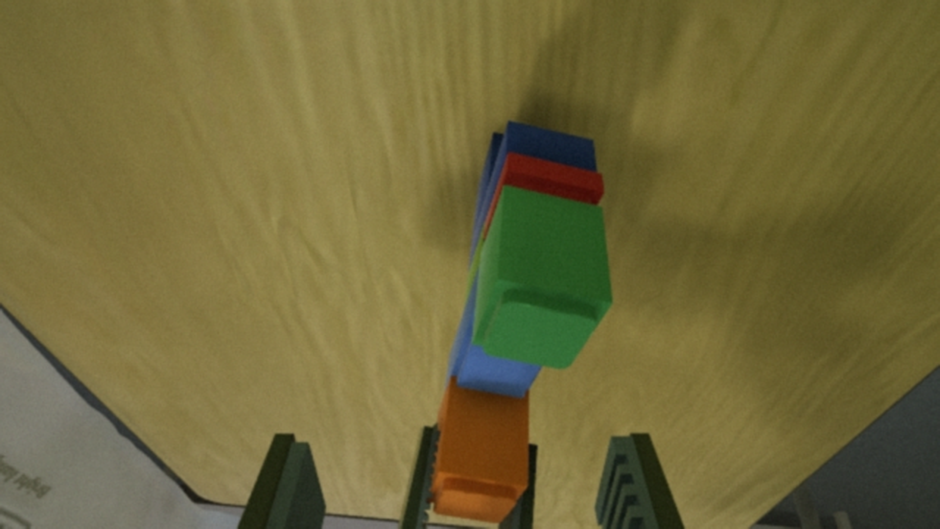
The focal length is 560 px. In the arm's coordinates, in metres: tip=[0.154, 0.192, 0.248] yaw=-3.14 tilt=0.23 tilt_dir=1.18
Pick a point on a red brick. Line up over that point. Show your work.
Red brick: pixel (535, 174)
Going straight down, the gripper lands at: (503, 62)
Gap right in the image ≈ 0.013 m
Gap up in the image ≈ 0.001 m
Image right, in the arm's axes = (cos(yaw), sin(yaw)) = (cos(-3.14), sin(-3.14)) = (-1.000, -0.002)
Image up, in the arm's axes = (-sin(yaw), cos(yaw)) = (0.002, -1.000)
Move = gap right × image right + gap up × image up = 0.013 × (-1.000, -0.002) + 0.001 × (0.002, -1.000) = (-0.013, -0.001) m
Goal = tip + move = (0.154, 0.192) + (-0.013, -0.001) = (0.141, 0.191) m
Length of the move = √((-0.013)² + (-0.001)²) = 0.013 m
Lined up before moving (within 0.02 m)? 0.013 < 0.02, so yes
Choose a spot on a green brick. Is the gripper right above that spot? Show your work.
Green brick: pixel (547, 310)
Going straight down, the gripper lands at: (503, 62)
Gap right in the image ≈ 0.017 m
Gap up in the image ≈ -0.005 m
Image right, in the arm's axes = (cos(yaw), sin(yaw)) = (cos(-3.14), sin(-3.14)) = (-1.000, -0.002)
Image up, in the arm's axes = (-sin(yaw), cos(yaw)) = (0.002, -1.000)
Move = gap right × image right + gap up × image up = 0.017 × (-1.000, -0.002) + (-0.005) × (0.002, -1.000) = (-0.017, 0.005) m
Goal = tip + move = (0.154, 0.192) + (-0.017, 0.005) = (0.137, 0.197) m
Length of the move = √((-0.017)² + 0.005²) = 0.018 m
Lined up (within 0.02 m)? 0.018 < 0.02, so yes
